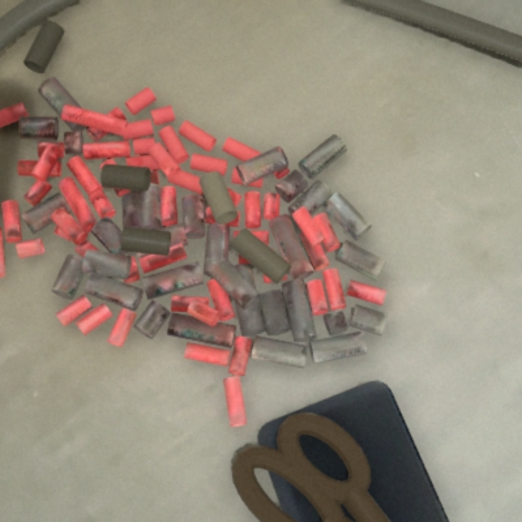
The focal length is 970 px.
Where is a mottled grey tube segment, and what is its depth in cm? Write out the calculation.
Pixel: (127, 300)
Opposite edges: (87, 281), (140, 301)
Size in the image = √((140 - 87)² + (301 - 281)²) = 57 px
Actual size ≈ 2.8 cm
Distance = focal length · actual size / size in the image = 970 · 2.8 / 57 = 47.6 cm
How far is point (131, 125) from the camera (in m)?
0.50
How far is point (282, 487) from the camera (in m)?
0.45
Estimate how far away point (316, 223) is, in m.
0.49
